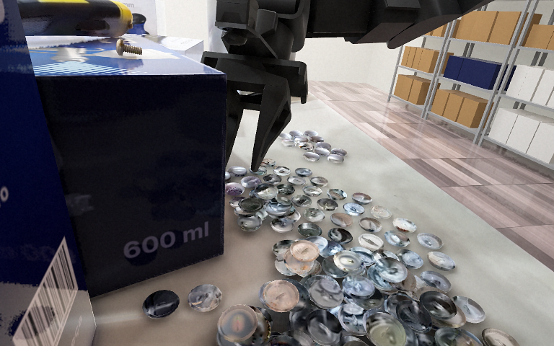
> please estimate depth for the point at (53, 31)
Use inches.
Depth: 8.9 inches.
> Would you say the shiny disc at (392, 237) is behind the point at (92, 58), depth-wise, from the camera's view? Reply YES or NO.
YES
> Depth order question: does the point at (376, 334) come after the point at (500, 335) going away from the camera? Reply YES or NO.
NO
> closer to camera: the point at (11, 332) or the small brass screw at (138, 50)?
Pretty sure it's the point at (11, 332).
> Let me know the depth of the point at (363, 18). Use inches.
It's roughly 17.5 inches from the lens.
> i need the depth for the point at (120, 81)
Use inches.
It's 5.9 inches away.
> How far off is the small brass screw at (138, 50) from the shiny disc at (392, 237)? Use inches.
About 9.3 inches apart.
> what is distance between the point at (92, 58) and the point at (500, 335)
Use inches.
roughly 11.3 inches
